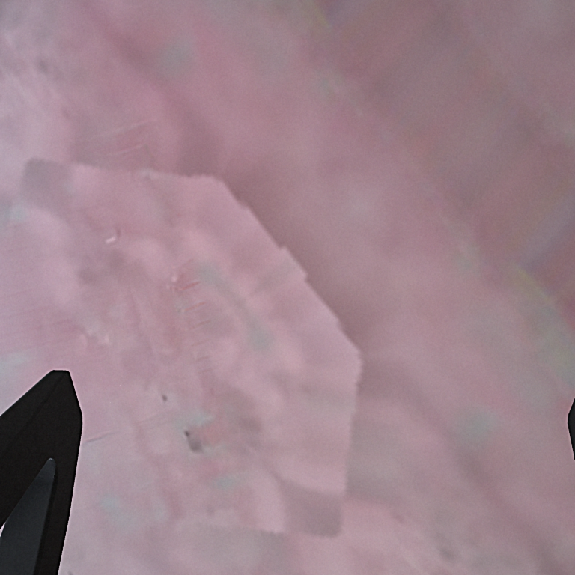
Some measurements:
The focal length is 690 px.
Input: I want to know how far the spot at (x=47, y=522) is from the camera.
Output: 10.9 centimetres
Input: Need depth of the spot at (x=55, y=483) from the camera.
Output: 11.2 centimetres
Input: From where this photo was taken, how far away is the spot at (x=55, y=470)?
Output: 11.3 centimetres
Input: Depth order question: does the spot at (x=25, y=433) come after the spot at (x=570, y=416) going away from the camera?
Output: no
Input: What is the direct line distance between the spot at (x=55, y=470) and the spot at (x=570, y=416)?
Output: 9.1 centimetres
